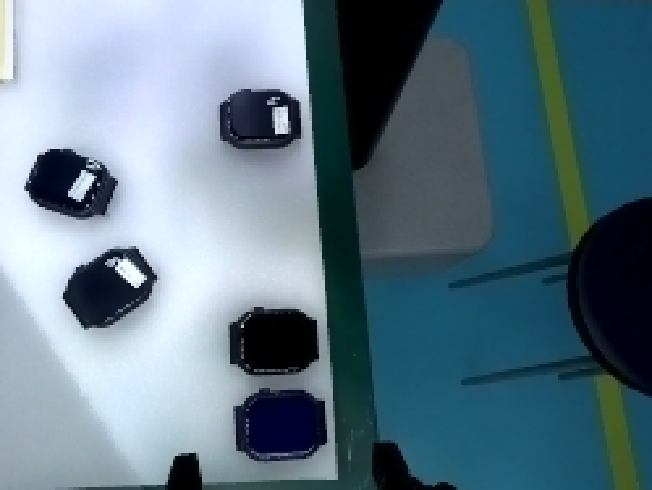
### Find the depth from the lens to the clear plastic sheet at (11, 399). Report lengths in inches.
About 8.9 inches from the camera.

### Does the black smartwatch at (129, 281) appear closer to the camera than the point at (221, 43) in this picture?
yes

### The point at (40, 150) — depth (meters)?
Around 0.284 meters.

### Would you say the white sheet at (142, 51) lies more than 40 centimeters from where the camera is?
no

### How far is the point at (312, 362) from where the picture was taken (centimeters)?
26.2 centimeters or so.

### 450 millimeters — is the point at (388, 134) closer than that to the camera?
no

